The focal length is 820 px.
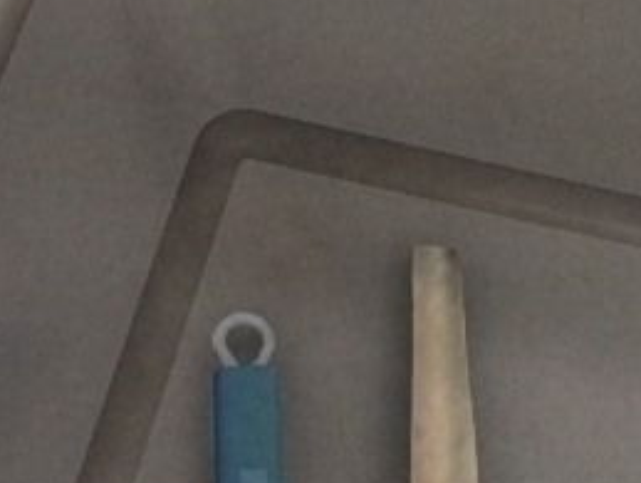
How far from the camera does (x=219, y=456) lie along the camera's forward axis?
160 mm

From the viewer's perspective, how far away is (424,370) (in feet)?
0.527

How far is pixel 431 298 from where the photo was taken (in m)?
0.168

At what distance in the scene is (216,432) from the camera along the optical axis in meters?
0.162

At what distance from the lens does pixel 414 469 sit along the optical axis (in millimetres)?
152

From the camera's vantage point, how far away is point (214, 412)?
0.540 feet

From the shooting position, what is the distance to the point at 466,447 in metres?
0.153

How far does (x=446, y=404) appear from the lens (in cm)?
15.7

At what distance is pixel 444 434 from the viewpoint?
155mm
